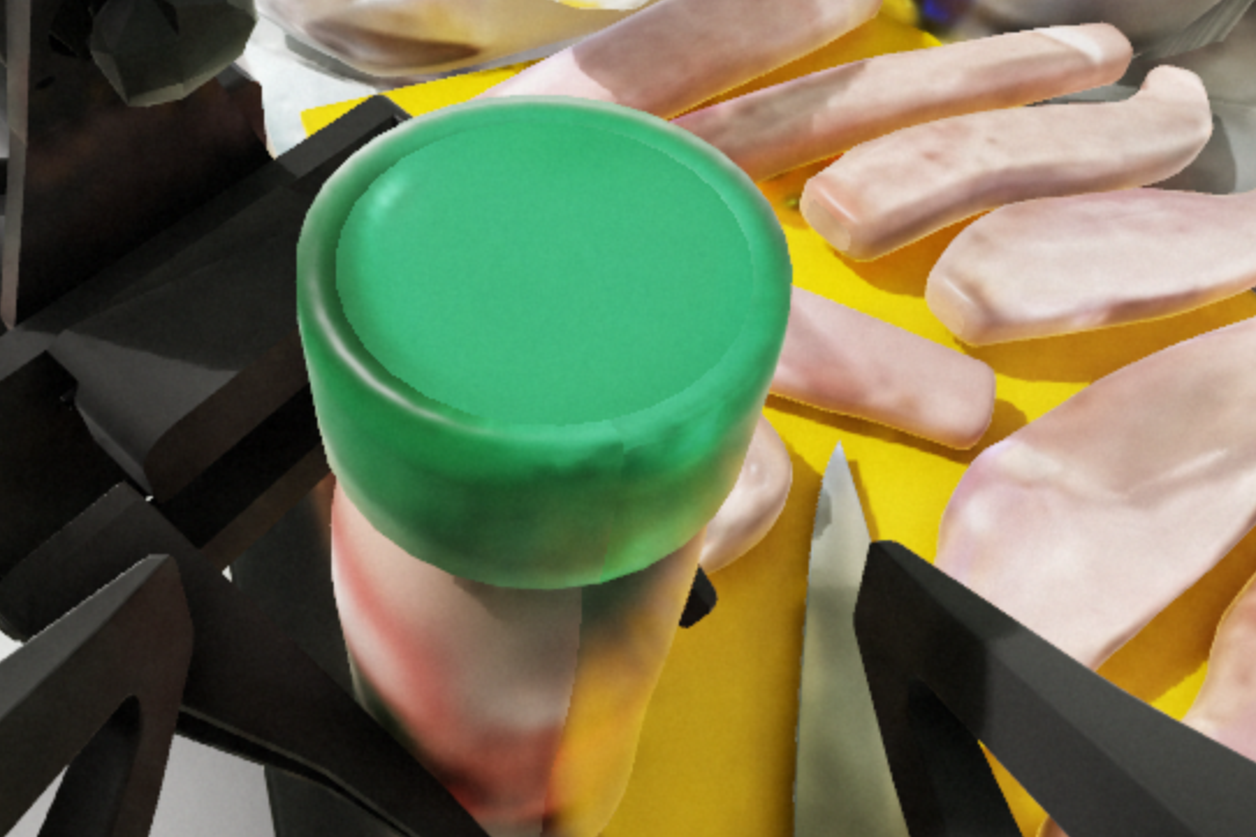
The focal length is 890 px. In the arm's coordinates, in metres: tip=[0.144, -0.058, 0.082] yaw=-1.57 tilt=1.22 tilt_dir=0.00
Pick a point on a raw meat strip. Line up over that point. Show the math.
Raw meat strip: at (1060, 256)
Going straight down, the gripper lands at: (525, 788)
Gap right in the picture ≈ 0.185 m
Gap up in the picture ≈ 0.162 m
Picture right, in the arm's axes = (cos(yaw), sin(yaw)) = (cos(-1.57), sin(-1.57)) = (0.001, -1.000)
Picture up, in the arm's axes = (-sin(yaw), cos(yaw)) = (1.000, 0.001)
Move = gap right * picture right + gap up * picture up = 0.185 * (0.001, -1.000) + 0.162 * (1.000, 0.001) = (0.162, -0.185) m
New position = tip + move = (0.144, -0.058) + (0.162, -0.185) = (0.306, -0.243) m
Distance to move = sqrt(0.162^2 + (-0.185)^2) = 0.246 m
Lined up already (within 0.02 m)? 0.246 >= 0.02, so no
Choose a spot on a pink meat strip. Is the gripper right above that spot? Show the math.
Pink meat strip: at (1125, 149)
Going straight down, the gripper lands at: (525, 788)
Gap right in the picture ≈ 0.246 m
Gap up in the picture ≈ 0.232 m
Picture right, in the arm's axes = (cos(yaw), sin(yaw)) = (cos(-1.57), sin(-1.57)) = (0.001, -1.000)
Picture up, in the arm's axes = (-sin(yaw), cos(yaw)) = (1.000, 0.001)
Move = gap right * picture right + gap up * picture up = 0.246 * (0.001, -1.000) + 0.232 * (1.000, 0.001) = (0.232, -0.246) m
New position = tip + move = (0.144, -0.058) + (0.232, -0.246) = (0.376, -0.304) m
Distance to move = sqrt(0.232^2 + (-0.246)^2) = 0.338 m
Lined up (within 0.02 m)? 0.338 >= 0.02, so no
